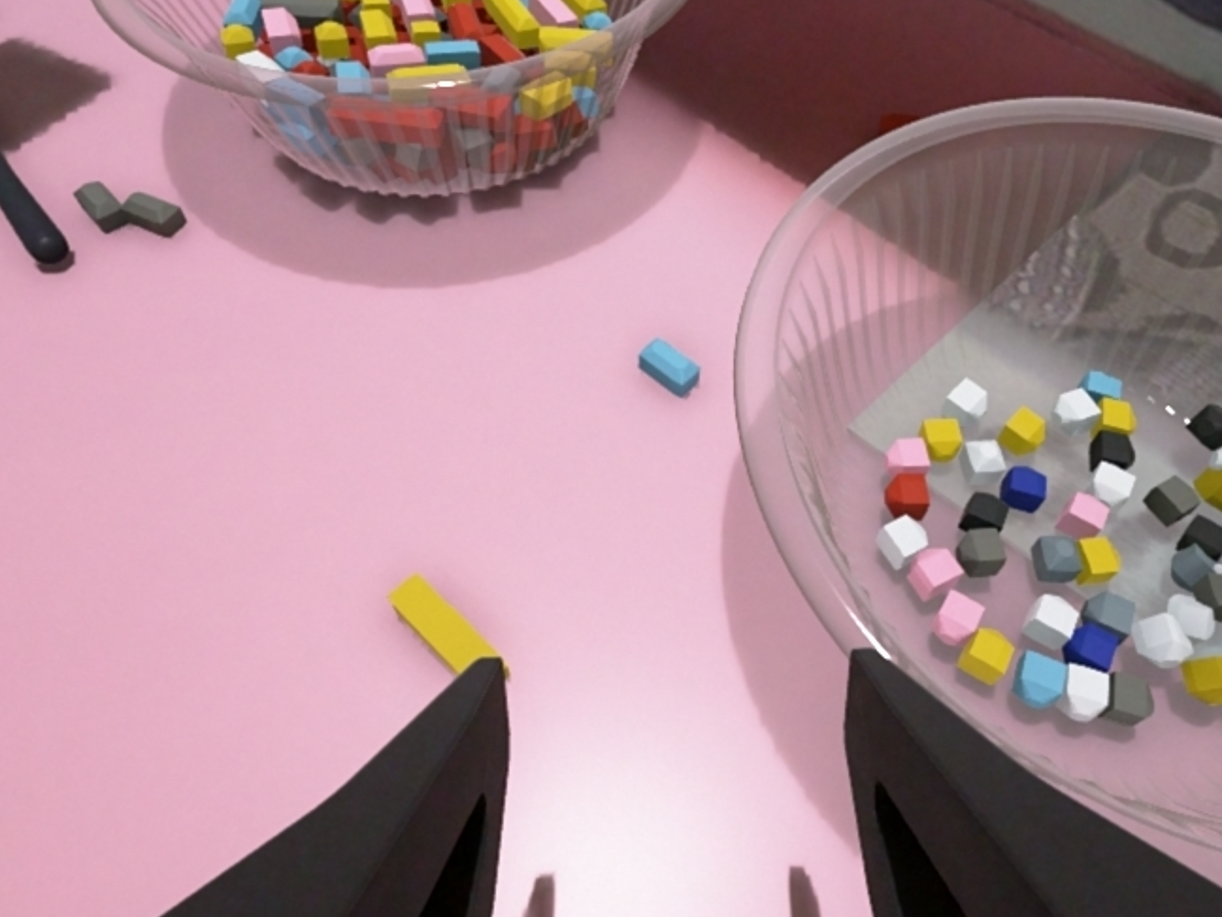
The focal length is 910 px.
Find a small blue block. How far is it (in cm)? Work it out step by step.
Pixel: (662, 353)
Edges: (643, 347), (694, 386)
Size in pixels = √((694 − 643)² + (386 − 347)²) = 64 px
Real size ≈ 1.6 cm
Distance from the camera = focal length × real size ÷ size in pixels = 910 × 1.6 ÷ 64 = 22.8 cm
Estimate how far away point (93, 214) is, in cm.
24.9
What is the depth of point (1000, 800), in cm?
7.0
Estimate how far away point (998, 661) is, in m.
0.180
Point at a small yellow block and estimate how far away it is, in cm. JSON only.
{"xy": [444, 631], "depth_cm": 18.5}
